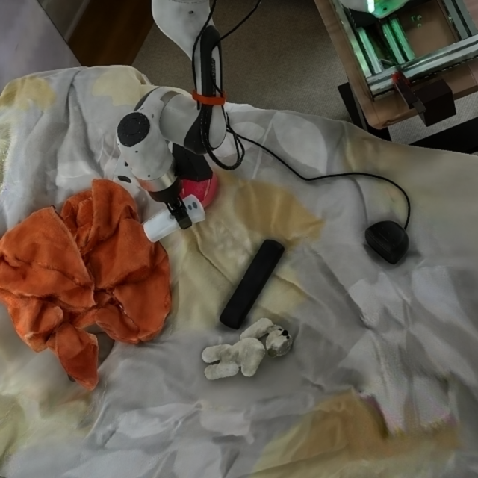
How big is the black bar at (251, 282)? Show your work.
True span ≈ 21.4 cm
Endpoints: (227, 326), (276, 241)
Apparent span = √((276 − 227)² + (326 − 241)²) = 98 px
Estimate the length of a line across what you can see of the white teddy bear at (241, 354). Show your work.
True span ≈ 19.5 cm
Endpoints: (205, 374), (286, 330)
Apparent span = √((286 − 205)² + (374 − 330)²) = 92 px
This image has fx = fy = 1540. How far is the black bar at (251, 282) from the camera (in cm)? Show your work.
Distance = focal length × true span ÷ apparent span = 1540 × 21.4 ÷ 98 = 336.3 cm
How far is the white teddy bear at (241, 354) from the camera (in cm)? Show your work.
Distance = focal length × true span ÷ apparent span = 1540 × 19.5 ÷ 92 = 326.4 cm
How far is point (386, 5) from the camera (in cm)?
338.5
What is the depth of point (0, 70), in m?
4.219
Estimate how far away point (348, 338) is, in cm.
316.6
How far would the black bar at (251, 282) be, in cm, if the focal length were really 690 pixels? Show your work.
Distance = focal length × true span ÷ apparent span = 690 × 21.4 ÷ 98 = 150.7 cm
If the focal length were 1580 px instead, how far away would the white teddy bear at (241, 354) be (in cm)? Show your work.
Distance = focal length × true span ÷ apparent span = 1580 × 19.5 ÷ 92 = 334.9 cm
